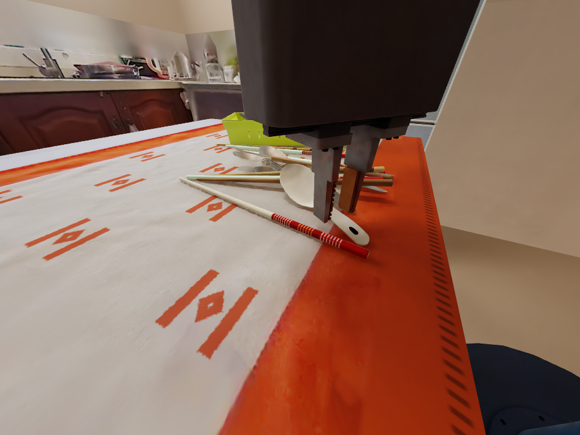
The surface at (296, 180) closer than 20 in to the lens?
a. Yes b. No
a
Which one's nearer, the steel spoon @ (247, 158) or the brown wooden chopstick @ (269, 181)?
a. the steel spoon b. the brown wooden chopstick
b
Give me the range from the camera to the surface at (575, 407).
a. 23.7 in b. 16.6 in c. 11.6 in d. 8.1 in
b
